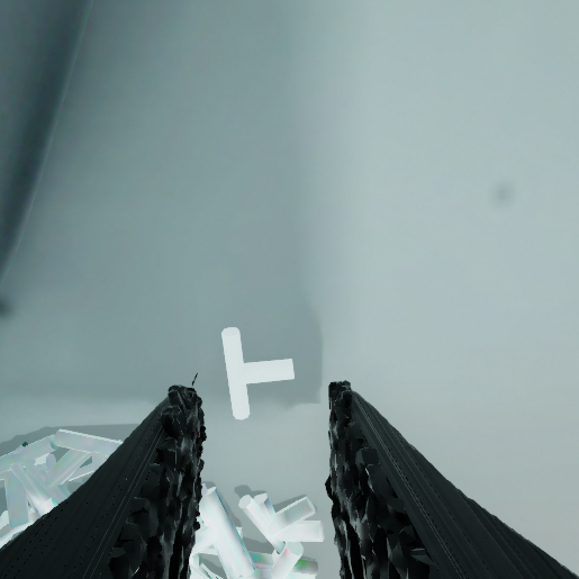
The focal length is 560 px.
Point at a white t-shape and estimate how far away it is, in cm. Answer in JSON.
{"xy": [238, 383], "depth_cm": 10.2}
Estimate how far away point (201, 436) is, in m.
0.098
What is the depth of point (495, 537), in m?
0.051
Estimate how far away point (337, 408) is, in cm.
8.4
